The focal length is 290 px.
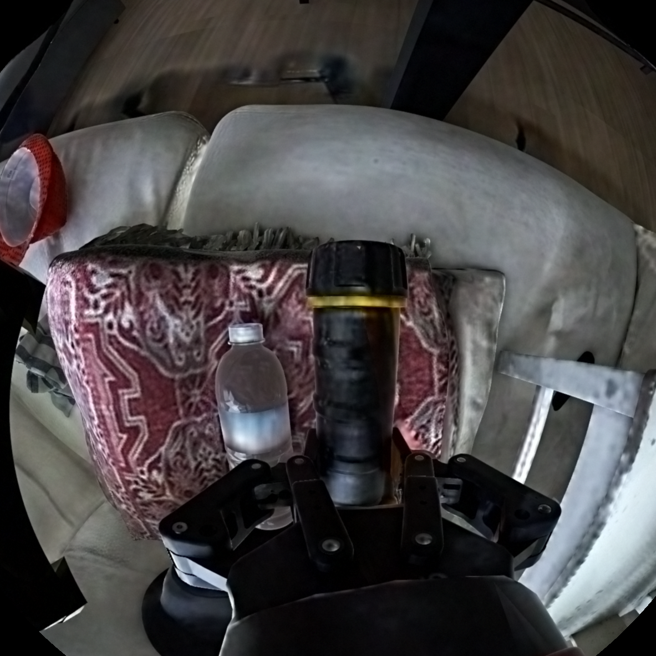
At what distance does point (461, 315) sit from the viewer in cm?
26.8

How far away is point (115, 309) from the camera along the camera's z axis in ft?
0.57

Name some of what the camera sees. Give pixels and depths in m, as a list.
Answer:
- red hat (34,213): 0.305 m

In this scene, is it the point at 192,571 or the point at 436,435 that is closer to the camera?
the point at 192,571

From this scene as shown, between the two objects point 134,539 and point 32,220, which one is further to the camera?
point 32,220

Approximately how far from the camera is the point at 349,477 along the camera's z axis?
132 millimetres

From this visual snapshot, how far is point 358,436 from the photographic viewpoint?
130 mm

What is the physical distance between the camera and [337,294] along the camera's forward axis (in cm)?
12.2

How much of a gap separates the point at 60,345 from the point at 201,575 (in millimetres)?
226

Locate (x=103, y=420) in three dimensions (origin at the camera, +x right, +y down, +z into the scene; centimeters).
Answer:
(-18.5, 7.6, 18.0)

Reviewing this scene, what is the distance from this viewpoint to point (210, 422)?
240 millimetres

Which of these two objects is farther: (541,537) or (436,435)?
(436,435)

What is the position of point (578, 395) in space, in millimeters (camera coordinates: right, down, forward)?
(204, 54, 168)

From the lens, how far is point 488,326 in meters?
0.29

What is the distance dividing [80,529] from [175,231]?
0.49 meters

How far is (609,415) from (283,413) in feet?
0.84

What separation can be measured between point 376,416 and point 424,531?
0.07 metres

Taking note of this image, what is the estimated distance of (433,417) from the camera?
24.1 cm
